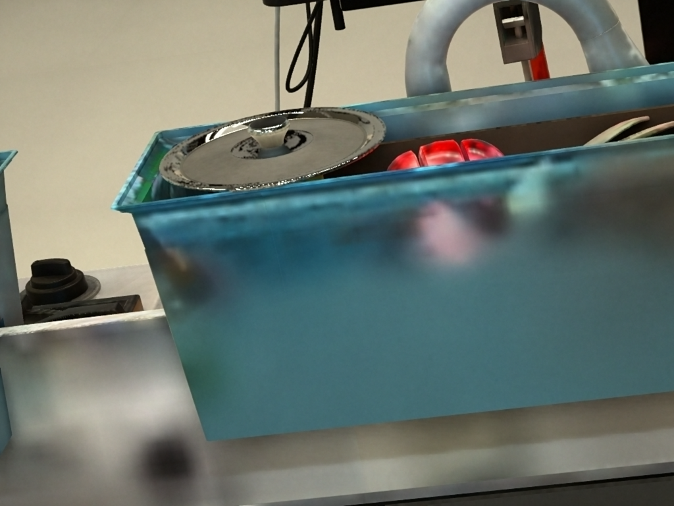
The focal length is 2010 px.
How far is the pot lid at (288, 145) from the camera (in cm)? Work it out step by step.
Actual size ≈ 9.8 cm
Edge pixels: (159, 171), (385, 126)
Apparent size = √((385 - 159)² + (171 - 126)²) = 230 px
Depth = focal length · actual size / apparent size = 2010 · 9.8 / 230 = 85.6 cm
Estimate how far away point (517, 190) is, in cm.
81.6
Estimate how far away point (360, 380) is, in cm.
86.4
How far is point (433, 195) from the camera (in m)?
0.820
